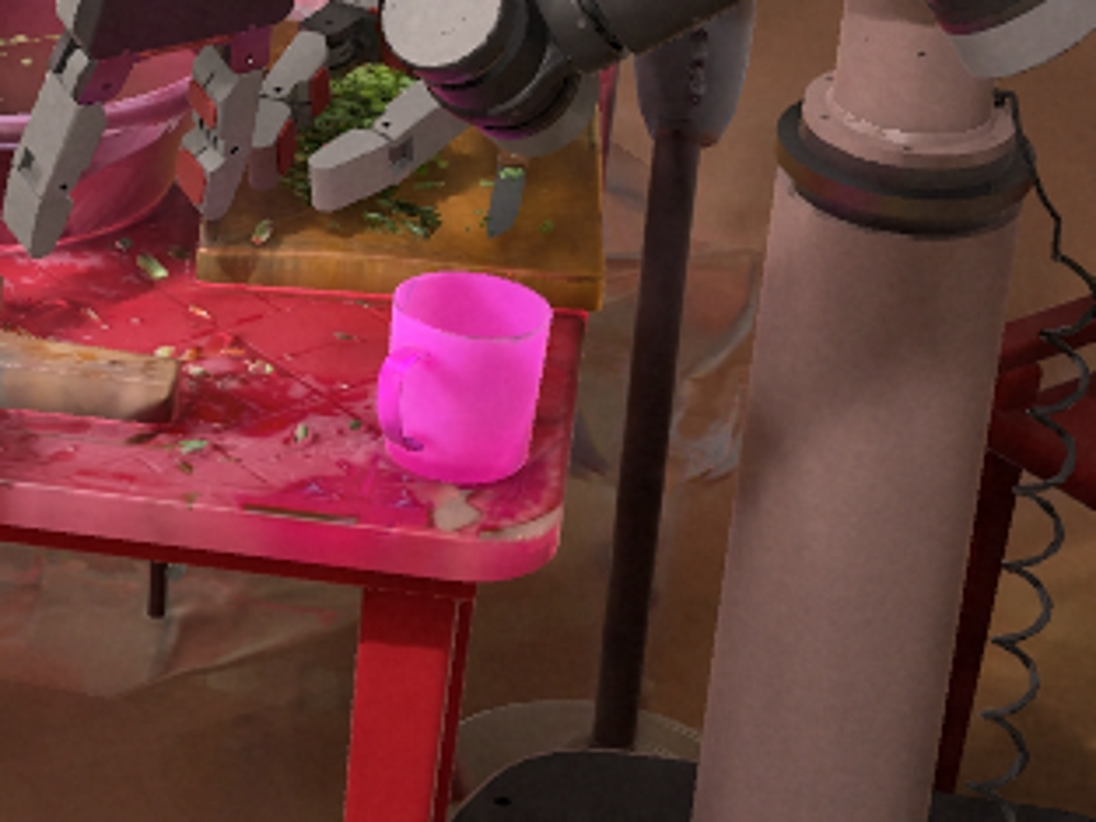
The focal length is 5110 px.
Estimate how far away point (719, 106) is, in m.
3.815
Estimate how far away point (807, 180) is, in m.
3.202
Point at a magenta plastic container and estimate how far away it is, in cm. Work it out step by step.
Position in the image: (474, 411)
Edge pixels: (442, 482), (478, 273)
Apparent span = √((478 - 442)² + (482 - 273)²) = 212 px
Physical span ≈ 13.0 cm
Depth = focal length × physical span / apparent span = 5110 × 13.0 / 212 = 313.3 cm
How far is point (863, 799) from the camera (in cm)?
336.6
